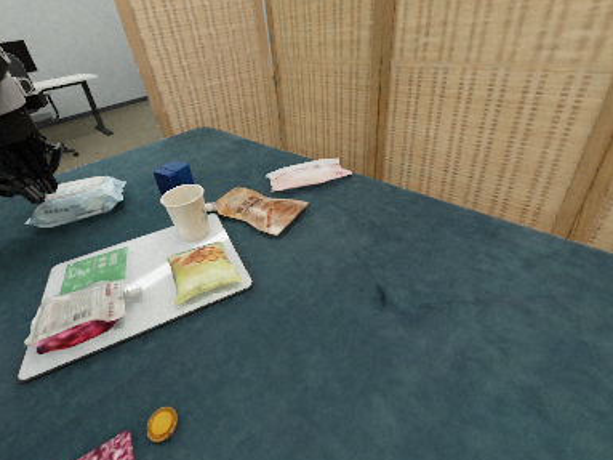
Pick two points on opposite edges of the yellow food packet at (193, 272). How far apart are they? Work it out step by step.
Real span ≈ 8.5 cm
Opposite edges: (172, 280), (228, 259)
Span in pixels = √((228 − 172)² + (280 − 259)²) = 60 px
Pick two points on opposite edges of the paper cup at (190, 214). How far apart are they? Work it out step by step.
Real span ≈ 10.4 cm
Opposite edges: (177, 187), (203, 238)
Span in pixels = √((203 − 177)² + (238 − 187)²) = 57 px
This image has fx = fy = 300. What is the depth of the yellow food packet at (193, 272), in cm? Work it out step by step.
Depth = focal length × real span ÷ span in pixels = 300 × 8.5 ÷ 60 = 42.5 cm
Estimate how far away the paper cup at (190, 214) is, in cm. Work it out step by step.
Depth = focal length × real span ÷ span in pixels = 300 × 10.4 ÷ 57 = 54.7 cm
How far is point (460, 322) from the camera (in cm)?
35.2
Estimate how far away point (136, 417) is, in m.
0.310
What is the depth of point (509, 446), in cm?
25.3
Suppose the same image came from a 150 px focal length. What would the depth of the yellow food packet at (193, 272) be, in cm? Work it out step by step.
Depth = focal length × real span ÷ span in pixels = 150 × 8.5 ÷ 60 = 21.2 cm
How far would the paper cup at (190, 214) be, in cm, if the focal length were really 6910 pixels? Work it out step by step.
Depth = focal length × real span ÷ span in pixels = 6910 × 10.4 ÷ 57 = 1260.8 cm
